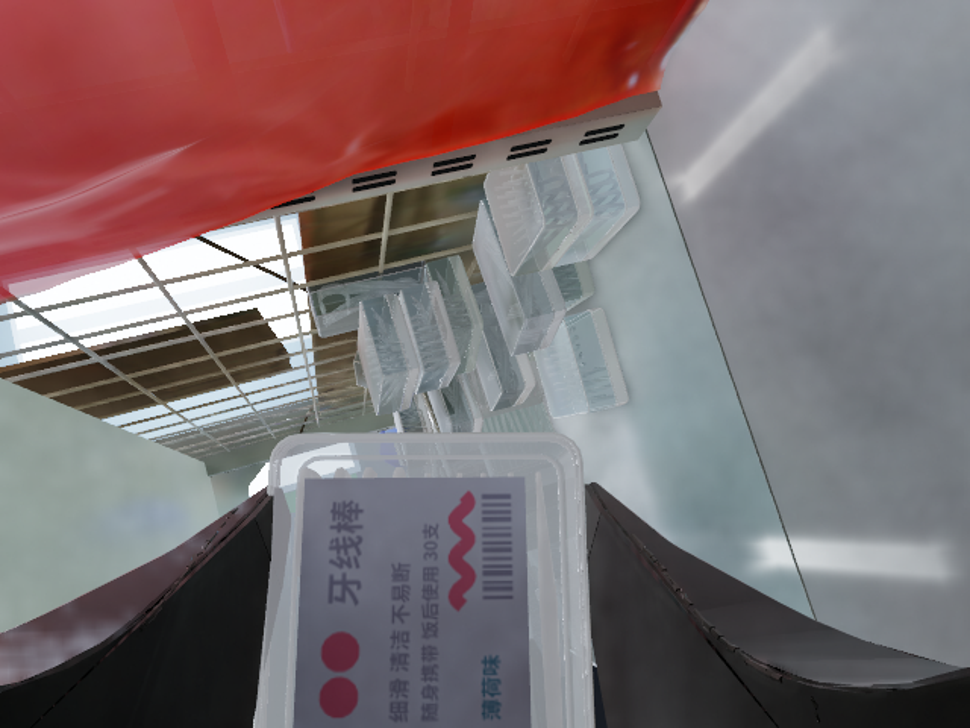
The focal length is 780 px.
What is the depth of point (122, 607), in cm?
8.8
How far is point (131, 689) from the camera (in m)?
0.083
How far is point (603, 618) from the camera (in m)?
0.127
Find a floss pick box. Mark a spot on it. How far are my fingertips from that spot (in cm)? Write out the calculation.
Where the fingertips would meet: pixel (430, 477), depth ≈ 14.3 cm
Floss pick box: pixel (444, 355), depth ≈ 48.7 cm
Ahead = object depth − fingertip depth = 48.7 − 14.3 = 34.4 cm
Right of the fingertips ≈ -1.5 cm
Down from the fingertips ≈ -2.6 cm
Straight-line distance = √(ahead² + right² + down²) = √(34.4² + (-1.5)² + (-2.6)²) = 34.5 cm
